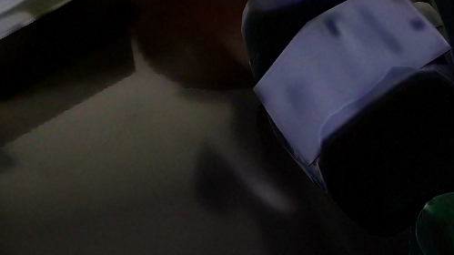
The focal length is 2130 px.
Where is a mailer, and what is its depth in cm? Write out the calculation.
Location: (340, 99)
Endpoints: (268, 118), (438, 31)
Size in the image = sqrt((438 - 268)^2 + (118 - 31)^2) = 191 px
Actual size: about 13.2 cm
Distance = focal length * actual size / size in the image = 2130 * 13.2 / 191 = 147.2 cm
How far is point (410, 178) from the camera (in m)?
1.401
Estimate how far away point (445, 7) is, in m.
1.578
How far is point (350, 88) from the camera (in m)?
1.451
